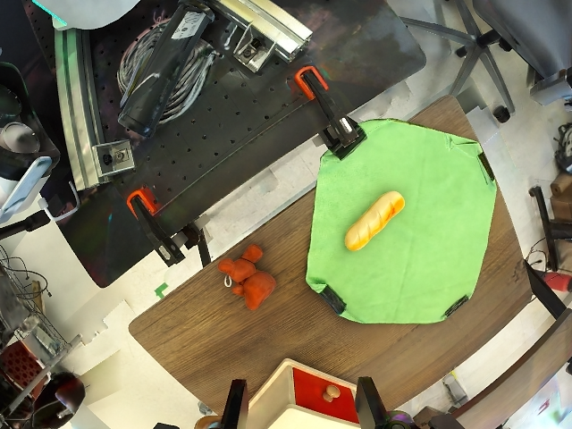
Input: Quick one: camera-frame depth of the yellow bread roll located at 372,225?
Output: 36.3 cm
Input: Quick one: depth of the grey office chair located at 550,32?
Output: 49.0 cm
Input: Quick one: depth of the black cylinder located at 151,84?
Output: 28.2 cm
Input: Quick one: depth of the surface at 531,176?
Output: 111.8 cm
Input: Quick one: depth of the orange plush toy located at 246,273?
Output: 36.2 cm
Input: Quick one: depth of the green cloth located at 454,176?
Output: 38.2 cm
